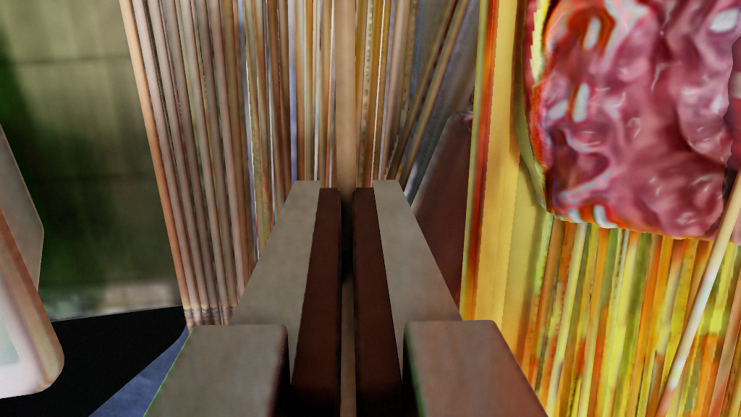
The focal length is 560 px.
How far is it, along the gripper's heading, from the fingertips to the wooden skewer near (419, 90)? 10.6 cm from the fingertips.
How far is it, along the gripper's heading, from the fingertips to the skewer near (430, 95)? 10.7 cm from the fingertips.
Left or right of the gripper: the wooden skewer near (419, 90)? From what I can see, right.
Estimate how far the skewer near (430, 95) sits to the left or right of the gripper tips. Approximately 2.8 cm right.
